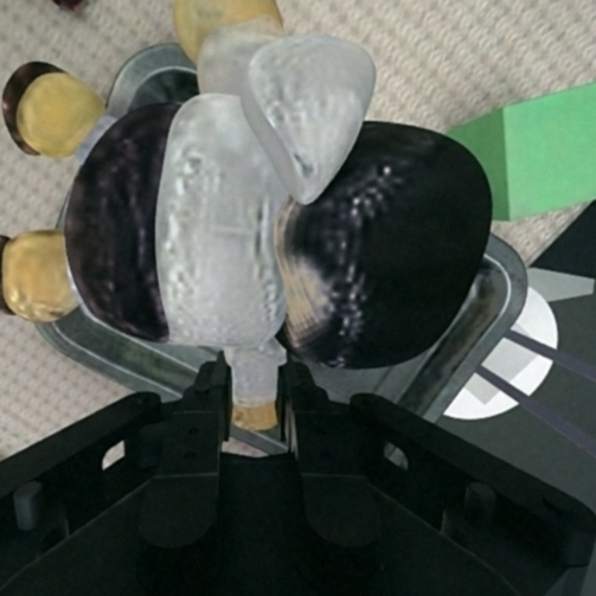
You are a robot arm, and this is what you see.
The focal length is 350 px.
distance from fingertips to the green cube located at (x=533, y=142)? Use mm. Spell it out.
One hundred sixty-two millimetres
